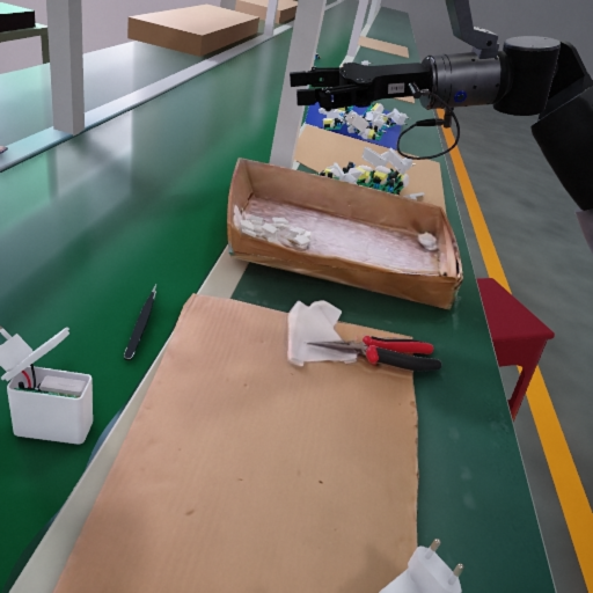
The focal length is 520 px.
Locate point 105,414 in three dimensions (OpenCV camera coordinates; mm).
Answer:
(-177, 109, 479)

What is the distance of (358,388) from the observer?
22.20 inches

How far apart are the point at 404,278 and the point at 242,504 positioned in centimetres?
39.1

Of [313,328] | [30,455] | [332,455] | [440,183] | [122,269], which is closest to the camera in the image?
[30,455]

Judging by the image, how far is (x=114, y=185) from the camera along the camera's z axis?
34.29 inches

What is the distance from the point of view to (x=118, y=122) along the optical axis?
3.712 feet

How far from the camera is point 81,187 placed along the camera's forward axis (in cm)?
84.4

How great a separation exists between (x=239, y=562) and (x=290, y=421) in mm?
149

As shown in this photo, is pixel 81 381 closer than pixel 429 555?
No

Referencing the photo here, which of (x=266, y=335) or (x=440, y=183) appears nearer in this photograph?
(x=266, y=335)

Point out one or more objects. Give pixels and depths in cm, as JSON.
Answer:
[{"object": "white cloth", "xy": [300, 321], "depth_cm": 63.9}, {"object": "dark grey tweezers", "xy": [129, 354], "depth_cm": 54.3}]

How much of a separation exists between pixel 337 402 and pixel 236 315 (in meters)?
0.170

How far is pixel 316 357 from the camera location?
0.593 m

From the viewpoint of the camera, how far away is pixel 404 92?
1.878 feet

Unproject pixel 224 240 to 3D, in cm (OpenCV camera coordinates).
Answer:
(-11.1, -8.6, 79.3)

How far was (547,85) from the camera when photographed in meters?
0.580

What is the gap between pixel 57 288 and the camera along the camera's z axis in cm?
61.5

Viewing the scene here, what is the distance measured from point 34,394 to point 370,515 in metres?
0.293
